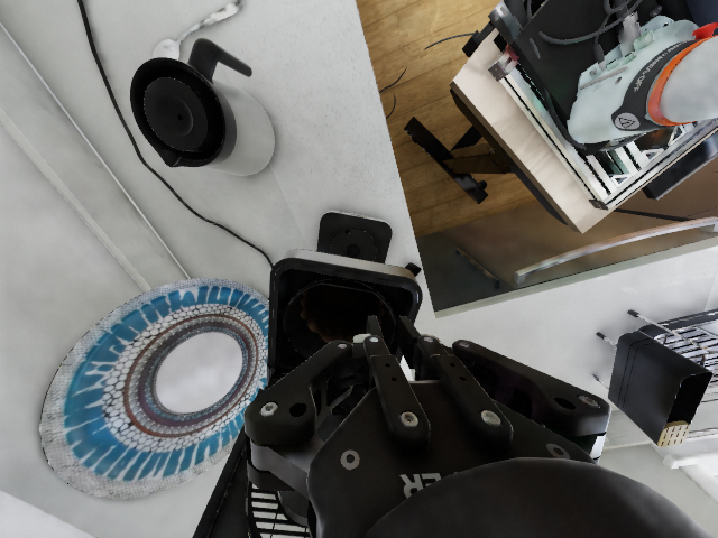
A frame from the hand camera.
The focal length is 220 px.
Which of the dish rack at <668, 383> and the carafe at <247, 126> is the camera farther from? the dish rack
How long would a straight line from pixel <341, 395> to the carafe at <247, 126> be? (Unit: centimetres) 44 cm
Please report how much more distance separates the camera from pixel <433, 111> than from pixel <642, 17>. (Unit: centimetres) 77 cm
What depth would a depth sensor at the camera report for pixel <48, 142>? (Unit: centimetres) 42 cm
